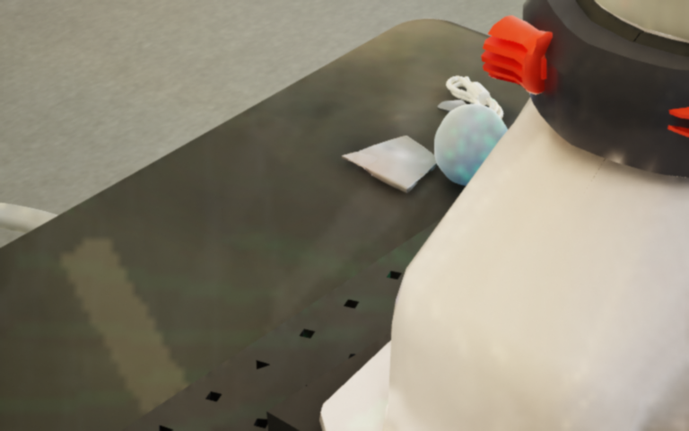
The range from the camera to pixel column 583, row 356 is 62.4 cm.
From the look of it, pixel column 521, row 343 is 63.4 cm from the camera.
Relative to the camera, pixel column 94, row 206 sits at a depth of 94.3 cm.
The Euclidean distance from pixel column 521, row 343 to pixel column 583, row 356 measures 2.0 cm.
